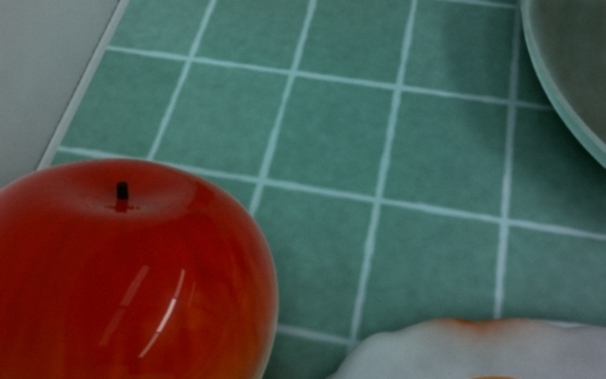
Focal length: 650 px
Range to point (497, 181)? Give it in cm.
21.1 cm from the camera.
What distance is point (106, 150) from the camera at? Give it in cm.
Maybe 22.6 cm.
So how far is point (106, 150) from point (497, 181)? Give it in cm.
13.2 cm or so.
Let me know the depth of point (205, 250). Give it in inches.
5.1 in or so.
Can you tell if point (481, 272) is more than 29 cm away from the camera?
nope
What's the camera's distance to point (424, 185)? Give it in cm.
Estimated at 21.2 cm.
